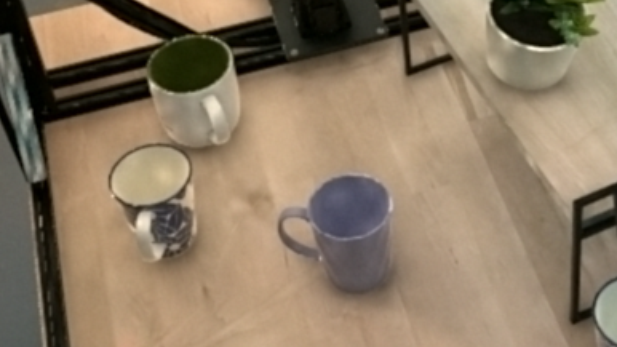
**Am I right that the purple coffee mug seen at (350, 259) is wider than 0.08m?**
Yes.

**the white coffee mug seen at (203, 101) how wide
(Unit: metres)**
0.09

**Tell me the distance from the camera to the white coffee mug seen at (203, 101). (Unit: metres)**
1.45

